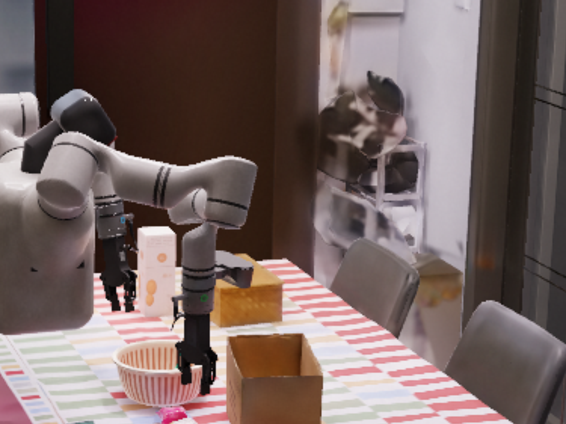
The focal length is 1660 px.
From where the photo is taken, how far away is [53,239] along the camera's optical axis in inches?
105.83

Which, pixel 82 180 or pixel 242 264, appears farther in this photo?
pixel 242 264

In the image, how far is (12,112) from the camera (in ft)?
9.812

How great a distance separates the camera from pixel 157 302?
365.5 centimetres

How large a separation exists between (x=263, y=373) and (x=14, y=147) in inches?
24.51

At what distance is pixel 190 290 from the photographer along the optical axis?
9.236 feet

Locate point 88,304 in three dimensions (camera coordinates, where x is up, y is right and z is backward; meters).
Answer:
(-0.157, -0.332, -2.820)

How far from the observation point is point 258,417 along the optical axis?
112.64 inches

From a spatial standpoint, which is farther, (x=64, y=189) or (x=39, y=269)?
(x=39, y=269)

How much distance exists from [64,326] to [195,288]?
23.3cm

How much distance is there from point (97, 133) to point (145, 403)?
0.585 m

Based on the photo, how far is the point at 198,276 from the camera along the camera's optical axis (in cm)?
280.6

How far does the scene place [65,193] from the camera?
2564 millimetres

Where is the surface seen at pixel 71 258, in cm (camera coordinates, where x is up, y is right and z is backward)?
(-7.8, -35.1, -275.2)

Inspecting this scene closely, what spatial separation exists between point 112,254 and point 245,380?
1.767 feet

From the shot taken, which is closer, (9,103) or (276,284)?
(9,103)

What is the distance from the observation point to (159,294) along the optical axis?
11.983ft
